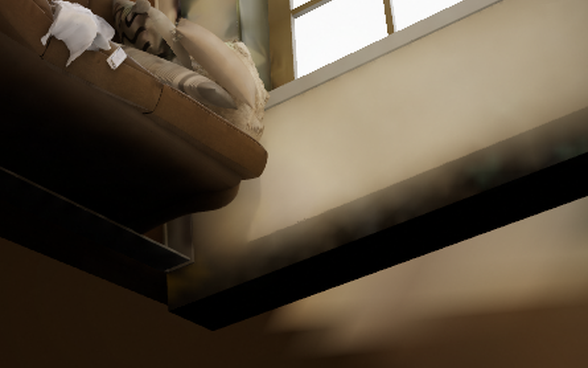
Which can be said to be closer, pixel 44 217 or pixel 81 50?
pixel 81 50

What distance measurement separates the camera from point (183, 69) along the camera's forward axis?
13.213 feet

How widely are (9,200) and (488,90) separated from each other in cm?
208.0

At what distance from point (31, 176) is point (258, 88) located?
1.160m

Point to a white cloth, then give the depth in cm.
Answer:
(75, 36), 332.3 cm

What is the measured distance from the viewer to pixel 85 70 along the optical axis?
342.9 cm

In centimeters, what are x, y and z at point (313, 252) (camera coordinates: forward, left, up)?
(438.7, -9.0, -30.7)

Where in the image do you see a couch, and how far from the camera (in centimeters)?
(90, 65), 344.4 centimeters

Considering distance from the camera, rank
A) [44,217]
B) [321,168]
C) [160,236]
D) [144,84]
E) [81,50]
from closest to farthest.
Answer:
[81,50], [144,84], [44,217], [321,168], [160,236]

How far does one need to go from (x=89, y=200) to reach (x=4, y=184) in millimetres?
409

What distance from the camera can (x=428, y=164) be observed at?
166.44 inches

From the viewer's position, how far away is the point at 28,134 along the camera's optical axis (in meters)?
3.755

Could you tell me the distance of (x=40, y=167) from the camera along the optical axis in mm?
3956

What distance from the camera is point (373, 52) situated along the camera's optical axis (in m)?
4.633

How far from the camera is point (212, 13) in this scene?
5.422 metres

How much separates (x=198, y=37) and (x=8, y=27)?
1.007 meters

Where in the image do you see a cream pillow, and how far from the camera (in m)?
(186,32), 4.028 m

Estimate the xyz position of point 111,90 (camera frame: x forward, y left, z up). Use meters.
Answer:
(3.536, 0.662, 0.338)

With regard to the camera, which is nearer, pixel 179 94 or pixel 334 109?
pixel 179 94

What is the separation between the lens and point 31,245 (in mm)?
4072
